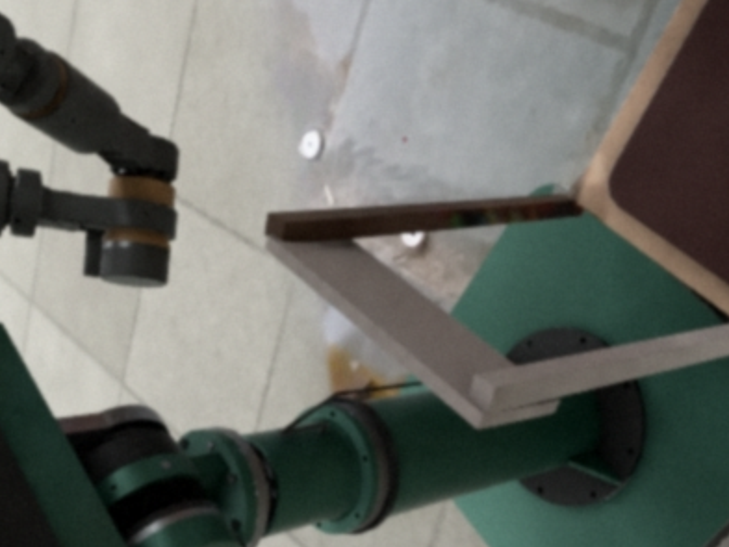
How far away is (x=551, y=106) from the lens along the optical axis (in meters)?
1.569

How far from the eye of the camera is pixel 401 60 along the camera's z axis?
5.957ft

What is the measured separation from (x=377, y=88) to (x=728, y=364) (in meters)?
0.998

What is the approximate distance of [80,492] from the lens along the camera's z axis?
2.194ft

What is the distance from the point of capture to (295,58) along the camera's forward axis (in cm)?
203.7

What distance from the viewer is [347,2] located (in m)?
1.920

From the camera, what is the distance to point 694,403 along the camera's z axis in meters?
1.120

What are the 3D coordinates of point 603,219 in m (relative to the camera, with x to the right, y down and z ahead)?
(0.259, -0.057, 0.979)

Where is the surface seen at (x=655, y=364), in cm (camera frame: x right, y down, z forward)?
(23.1, 7.1, 70.8)

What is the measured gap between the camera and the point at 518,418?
61.9 centimetres

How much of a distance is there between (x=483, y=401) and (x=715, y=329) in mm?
301

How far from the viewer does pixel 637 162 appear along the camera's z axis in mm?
933

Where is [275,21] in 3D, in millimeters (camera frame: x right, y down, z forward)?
(-189, -549, 2083)

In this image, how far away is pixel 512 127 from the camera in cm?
162.7

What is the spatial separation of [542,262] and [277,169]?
94.2cm

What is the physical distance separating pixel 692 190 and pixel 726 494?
1.395ft
